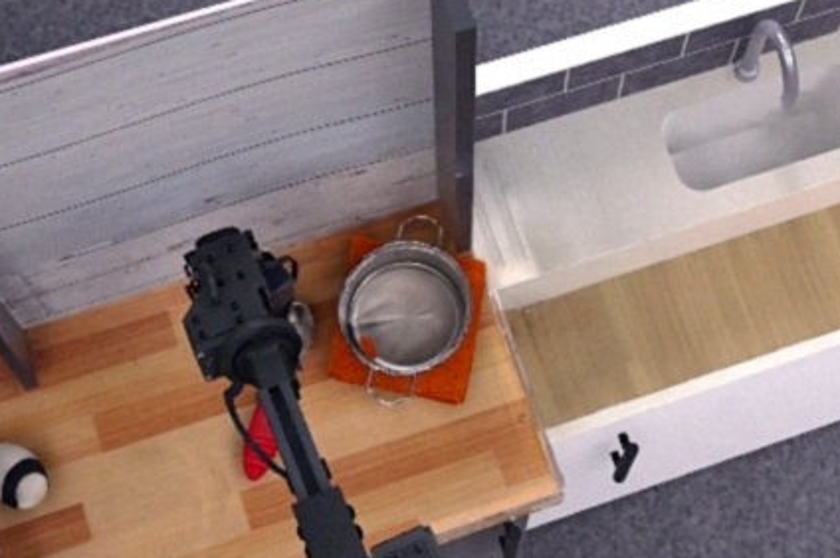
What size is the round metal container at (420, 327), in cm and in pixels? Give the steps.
Physical size ≈ 10.3 cm
Opposite edges: (357, 357), (454, 261)
Size in the image = sqrt((454 - 357)^2 + (357 - 261)^2) = 136 px
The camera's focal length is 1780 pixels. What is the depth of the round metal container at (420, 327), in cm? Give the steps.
Depth = focal length * physical size / size in the image = 1780 * 10.3 / 136 = 134.8 cm
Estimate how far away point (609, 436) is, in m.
1.533
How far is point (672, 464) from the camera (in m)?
1.819
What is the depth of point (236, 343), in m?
1.037
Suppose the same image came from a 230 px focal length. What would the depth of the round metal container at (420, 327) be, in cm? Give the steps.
Depth = focal length * physical size / size in the image = 230 * 10.3 / 136 = 17.4 cm
